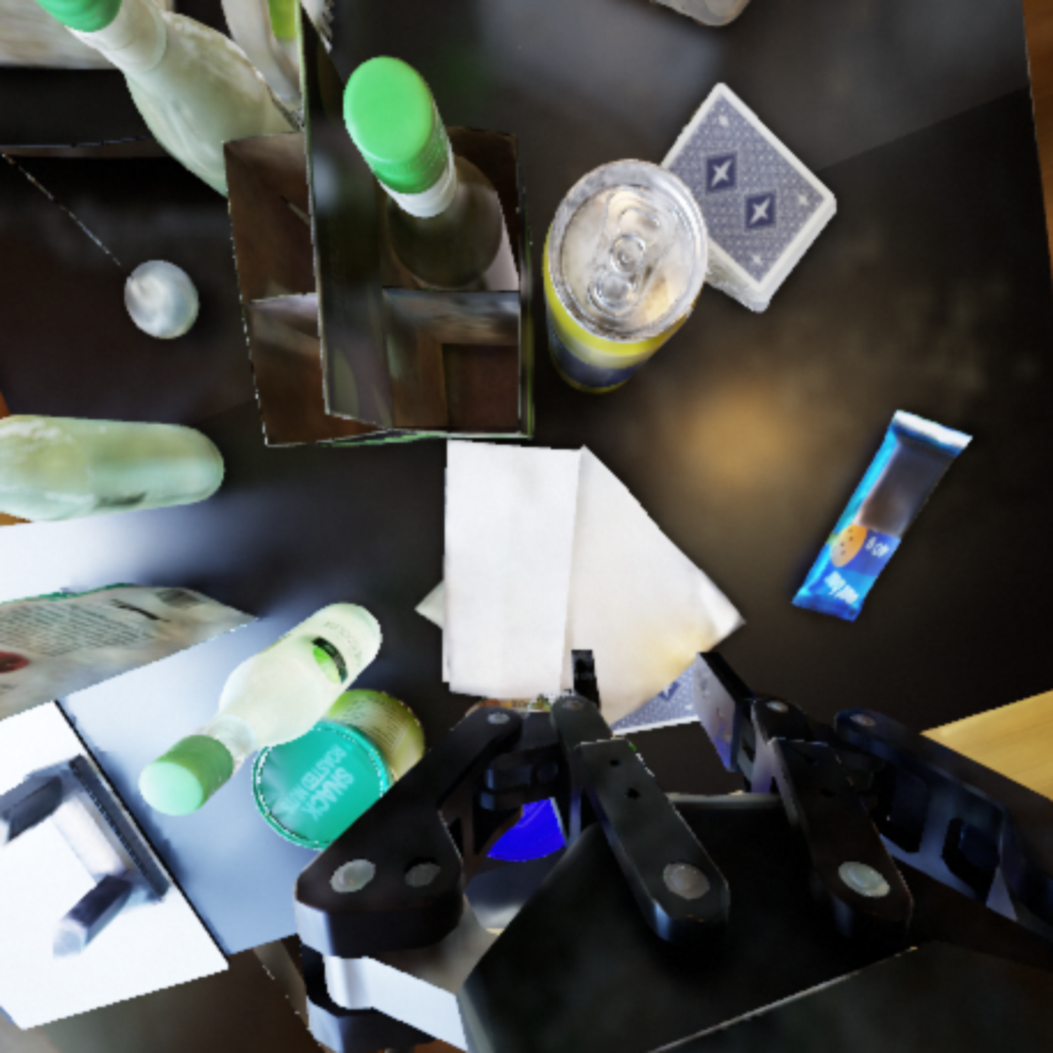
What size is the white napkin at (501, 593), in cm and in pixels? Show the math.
Physical size: about 17.3 cm
Endpoints: (493, 697), (514, 447)
Apparent size = sqrt((514 - 493)^2 + (697 - 447)^2) = 251 px
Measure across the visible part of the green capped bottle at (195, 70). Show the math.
Physical size: about 4.3 cm
Endpoints: (142, 114), (232, 42)
Apparent size = sqrt((232 - 142)^2 + (114 - 42)^2) = 115 px
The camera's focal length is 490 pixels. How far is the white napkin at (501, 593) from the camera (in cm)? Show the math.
Depth = focal length * physical size / apparent size = 490 * 17.3 / 251 = 33.8 cm
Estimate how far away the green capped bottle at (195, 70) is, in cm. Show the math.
Depth = focal length * physical size / apparent size = 490 * 4.3 / 115 = 18.3 cm
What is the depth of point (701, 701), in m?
0.161
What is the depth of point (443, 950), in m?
0.070
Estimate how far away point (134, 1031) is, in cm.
92.4
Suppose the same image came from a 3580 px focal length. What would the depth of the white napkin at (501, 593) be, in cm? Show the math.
Depth = focal length * physical size / apparent size = 3580 * 17.3 / 251 = 246.7 cm
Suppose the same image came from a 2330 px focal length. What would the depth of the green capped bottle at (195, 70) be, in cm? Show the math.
Depth = focal length * physical size / apparent size = 2330 * 4.3 / 115 = 87.1 cm
